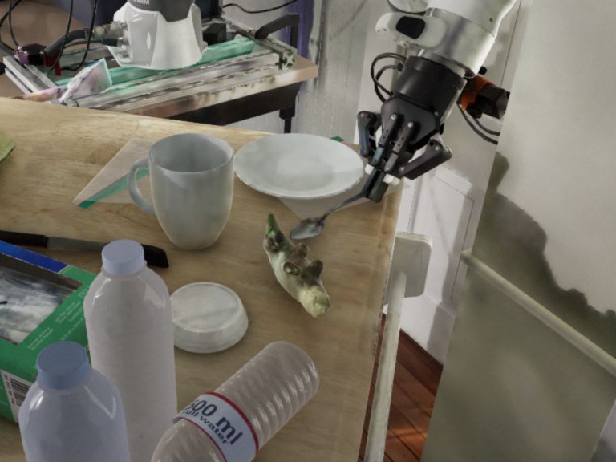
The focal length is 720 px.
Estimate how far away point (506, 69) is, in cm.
148.8
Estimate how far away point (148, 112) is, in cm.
131.3
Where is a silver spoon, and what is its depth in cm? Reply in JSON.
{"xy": [310, 228], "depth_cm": 84.0}
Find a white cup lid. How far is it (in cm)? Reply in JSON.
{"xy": [210, 326], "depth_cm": 69.6}
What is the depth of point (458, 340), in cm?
100.8
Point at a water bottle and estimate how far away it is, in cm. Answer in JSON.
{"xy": [92, 419], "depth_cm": 41.2}
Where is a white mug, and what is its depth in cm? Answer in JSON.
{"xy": [205, 182], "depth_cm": 76.1}
